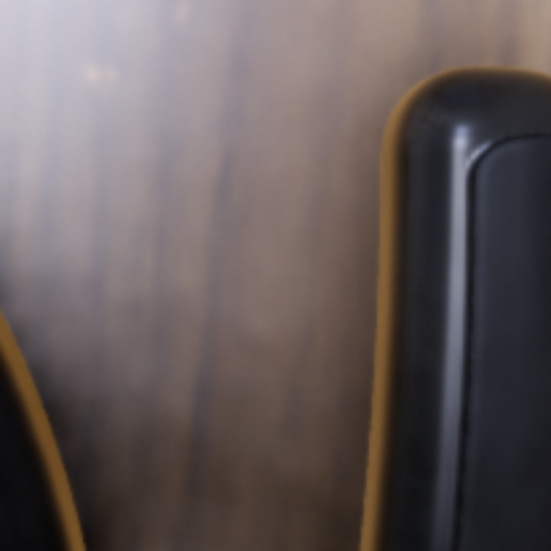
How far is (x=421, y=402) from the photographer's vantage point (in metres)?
0.138

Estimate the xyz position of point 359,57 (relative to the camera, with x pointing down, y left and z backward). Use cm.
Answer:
(-2.2, -0.9, -15.7)

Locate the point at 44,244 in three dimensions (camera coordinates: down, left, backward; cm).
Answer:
(-0.3, 2.4, -15.7)

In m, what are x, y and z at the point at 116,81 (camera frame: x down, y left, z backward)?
(-0.020, 0.016, -0.156)

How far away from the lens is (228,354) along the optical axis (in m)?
0.158

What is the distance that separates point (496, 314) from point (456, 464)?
14 mm

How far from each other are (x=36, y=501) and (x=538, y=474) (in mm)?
45

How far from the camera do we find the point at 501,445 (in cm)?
13.7

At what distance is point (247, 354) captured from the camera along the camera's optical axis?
0.158m

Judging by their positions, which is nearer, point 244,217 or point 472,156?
point 472,156

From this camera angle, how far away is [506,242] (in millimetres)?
136

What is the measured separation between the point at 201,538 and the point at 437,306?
0.039 m

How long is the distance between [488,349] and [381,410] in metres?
0.013

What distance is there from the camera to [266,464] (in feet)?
0.519

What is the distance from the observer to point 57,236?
6.16 inches

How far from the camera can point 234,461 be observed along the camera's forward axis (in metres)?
0.158

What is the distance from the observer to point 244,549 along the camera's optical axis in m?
0.158

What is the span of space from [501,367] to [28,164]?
0.053 metres
